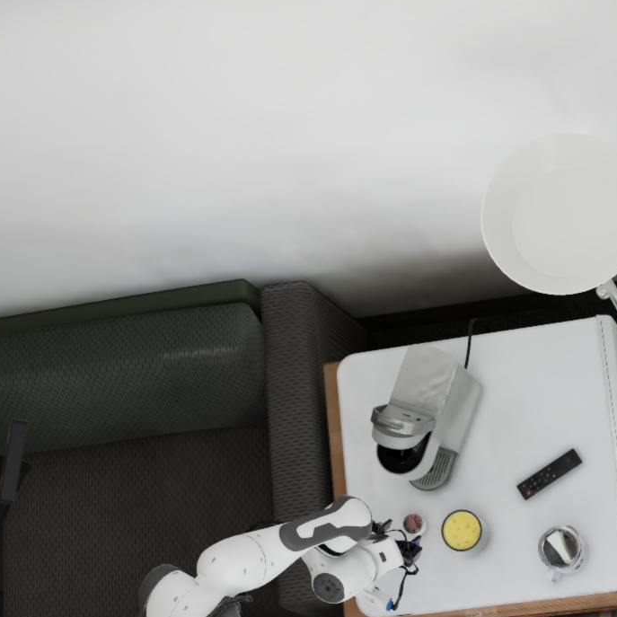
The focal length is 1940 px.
Looking at this photo, what's the depth of the dark cylindrical container at (463, 540)?

4.2 metres

distance camera the gray coffee maker at (426, 457)

4.1 metres

So how far is the spot at (169, 339) from the dark cylindrical container at (463, 540)?

0.8 metres

How long would a straight line from the spot at (291, 570) to the spot at (190, 599) be?

0.8 metres

please estimate depth for the spot at (190, 599)

3.7 metres

